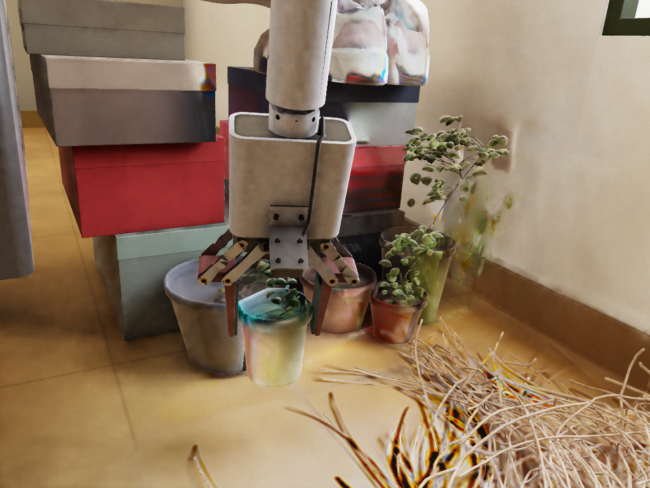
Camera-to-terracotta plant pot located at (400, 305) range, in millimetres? 686
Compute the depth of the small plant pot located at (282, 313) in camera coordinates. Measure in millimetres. 477
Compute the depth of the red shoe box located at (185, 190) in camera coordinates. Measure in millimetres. 672
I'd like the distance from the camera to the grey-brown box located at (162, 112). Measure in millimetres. 601
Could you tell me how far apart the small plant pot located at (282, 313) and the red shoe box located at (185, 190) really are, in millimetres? 269
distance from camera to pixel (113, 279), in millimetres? 712
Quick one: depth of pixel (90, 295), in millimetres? 803
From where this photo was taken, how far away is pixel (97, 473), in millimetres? 478
